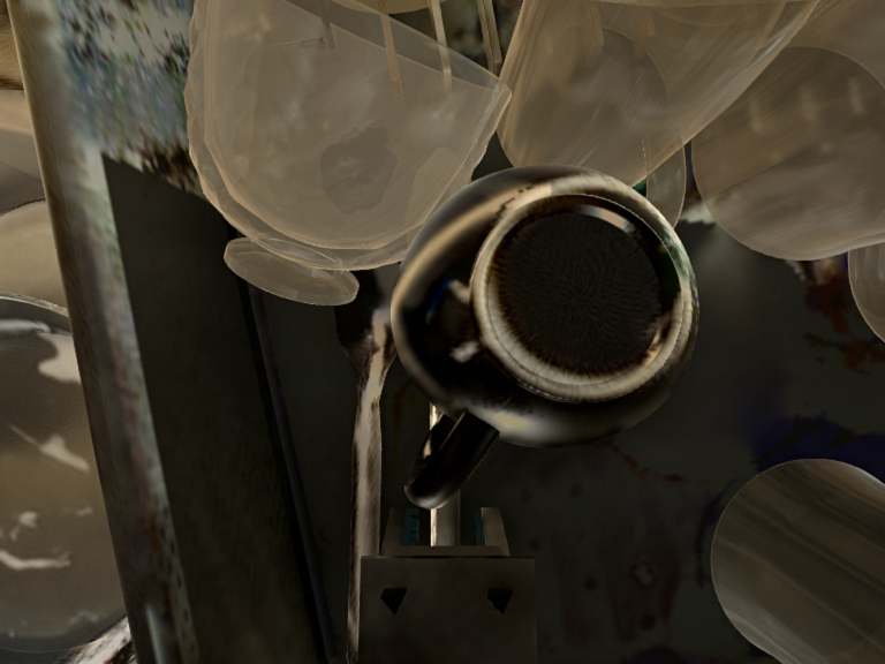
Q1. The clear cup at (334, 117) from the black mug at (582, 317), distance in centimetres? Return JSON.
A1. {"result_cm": 6.9}

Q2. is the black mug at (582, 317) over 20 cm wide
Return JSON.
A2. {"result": false}

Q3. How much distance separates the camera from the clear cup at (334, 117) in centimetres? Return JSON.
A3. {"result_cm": 11.3}

